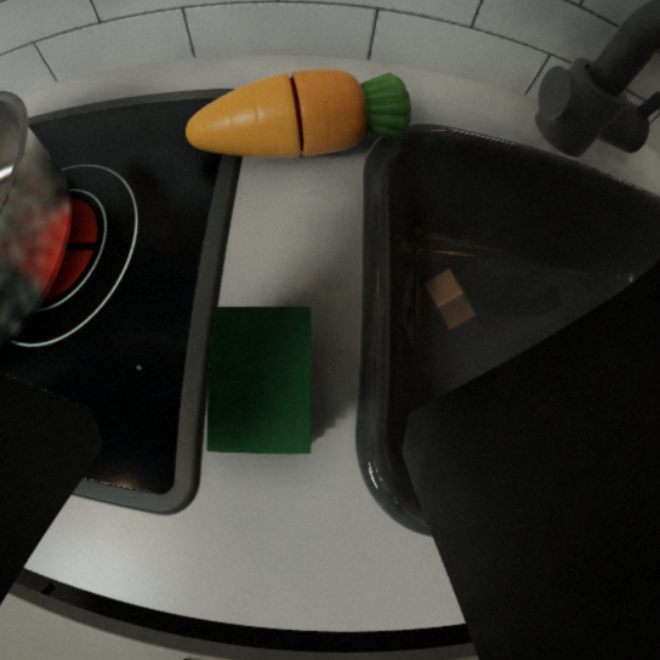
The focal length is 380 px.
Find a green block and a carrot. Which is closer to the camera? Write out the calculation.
Green block: at (269, 398), depth: about 9.6 cm
Carrot: at (221, 129), depth: about 12.7 cm
Comparison: 9.6 < 12.7
Closer to the camera: green block
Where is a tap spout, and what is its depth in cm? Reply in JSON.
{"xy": [607, 67], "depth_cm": 10.2}
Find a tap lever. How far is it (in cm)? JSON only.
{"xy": [649, 107], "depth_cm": 11.2}
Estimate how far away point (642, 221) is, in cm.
16.5
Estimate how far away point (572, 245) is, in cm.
19.9
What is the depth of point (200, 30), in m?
0.15
